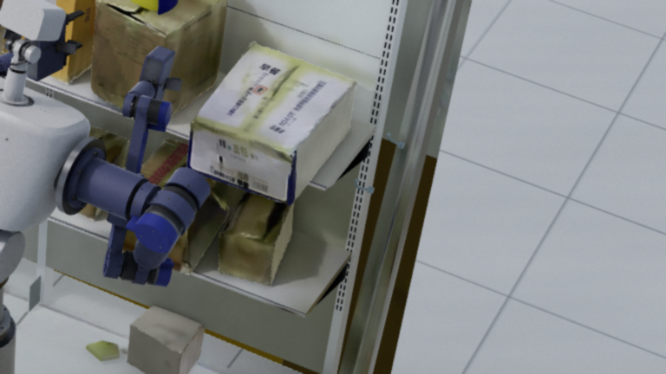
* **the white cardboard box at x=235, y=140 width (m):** 0.3
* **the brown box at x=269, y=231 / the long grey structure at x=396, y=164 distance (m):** 0.4
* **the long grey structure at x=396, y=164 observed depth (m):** 4.4
